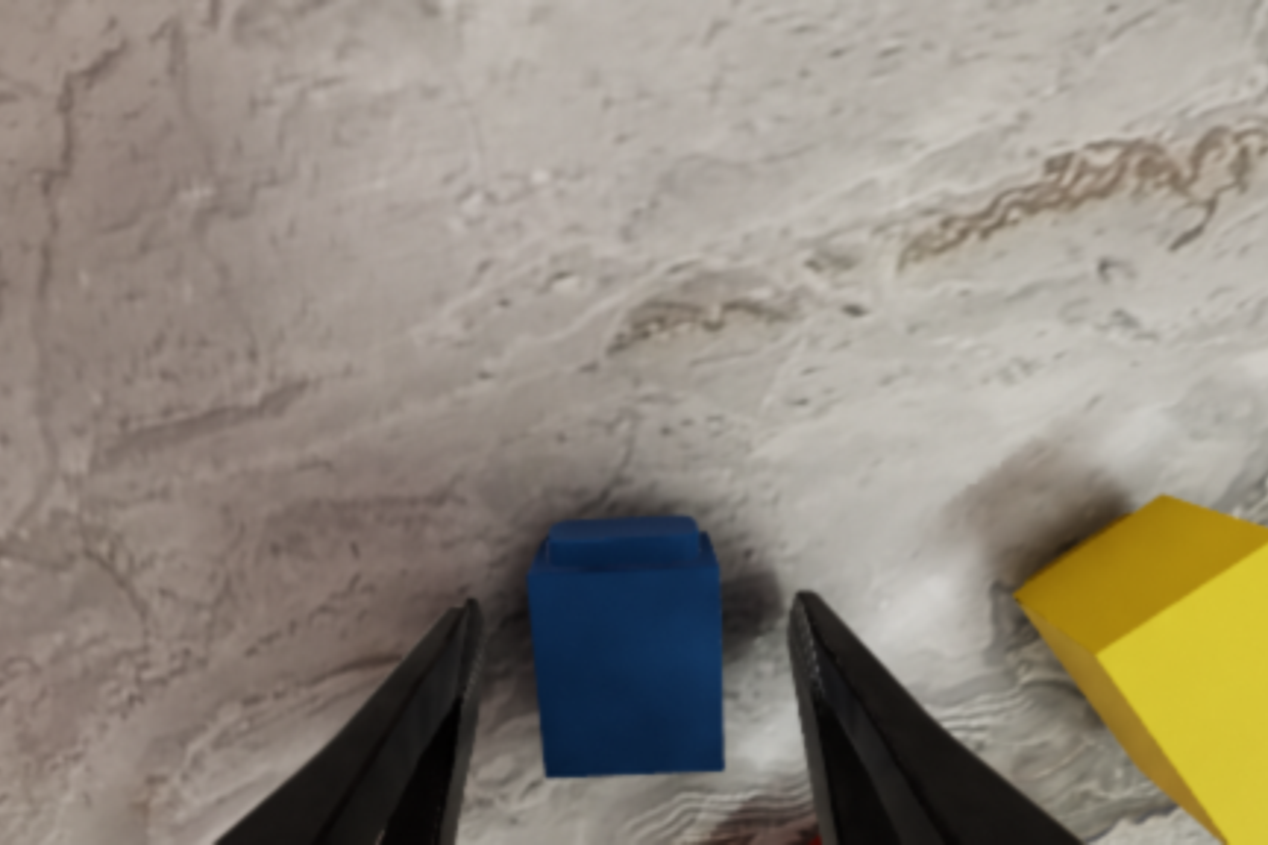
Operator: Measure the blue toy brick seen at (597, 638) for me, longest side.
Robot: 4 cm
Operator: Tell me the distance between the camera and the yellow toy brick seen at (1149, 605).
Robot: 8 cm
Operator: distance between the blue toy brick seen at (597, 638) and the yellow toy brick seen at (1149, 605)?
Robot: 9 cm
Operator: Estimate the blue toy brick seen at (597, 638)'s real width, not how big it looks in the image.
Robot: 3 cm
Operator: Report the depth value at the blue toy brick seen at (597, 638).
Robot: 9 cm
